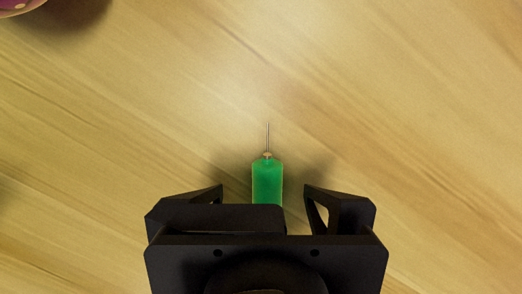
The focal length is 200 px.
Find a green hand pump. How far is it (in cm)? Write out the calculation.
Pixel: (264, 182)
Edges: (252, 164), (282, 164)
Size in pixels = 282 - 252 = 30 px
Real size ~ 2.8 cm
Depth = focal length * real size / size in pixels = 200 * 2.8 / 30 = 18.7 cm
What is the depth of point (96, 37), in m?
0.170
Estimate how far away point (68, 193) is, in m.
0.217
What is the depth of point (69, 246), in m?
0.240
